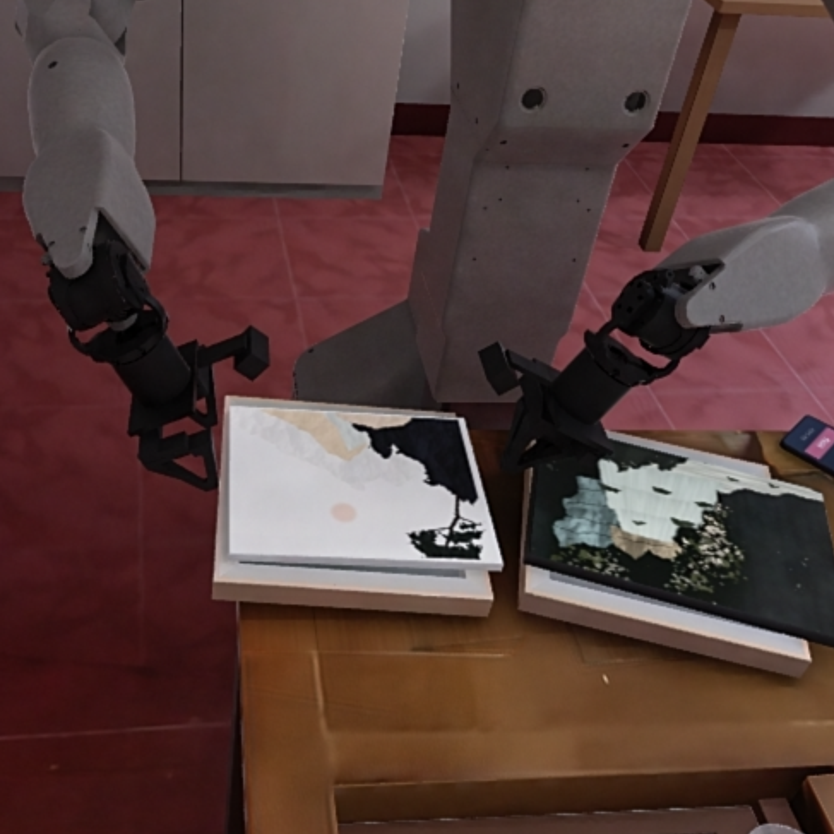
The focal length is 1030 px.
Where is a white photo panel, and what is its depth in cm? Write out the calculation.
Location: (365, 466)
Edge pixels: (228, 483), (484, 493)
Apparent span = √((484 − 228)² + (493 − 483)²) = 256 px
Real span ≈ 25.8 cm
Depth = focal length × real span ÷ apparent span = 1030 × 25.8 ÷ 256 = 103.8 cm
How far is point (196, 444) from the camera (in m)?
0.907
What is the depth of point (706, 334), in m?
0.897
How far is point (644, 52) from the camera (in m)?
1.121
